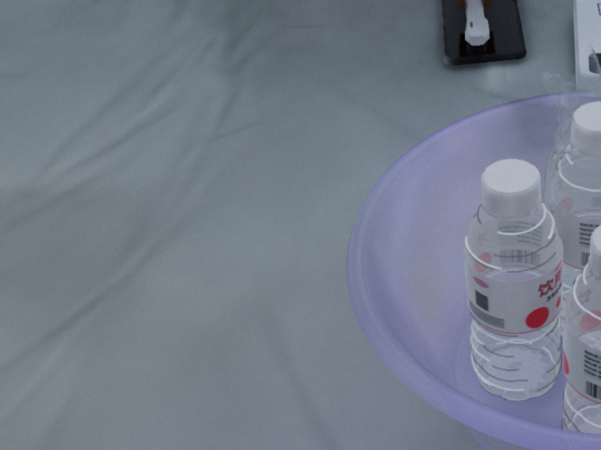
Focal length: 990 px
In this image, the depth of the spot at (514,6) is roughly 102.5 cm.
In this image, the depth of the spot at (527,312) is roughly 59.5 cm.
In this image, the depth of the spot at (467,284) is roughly 61.5 cm.
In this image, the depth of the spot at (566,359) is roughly 56.6 cm.
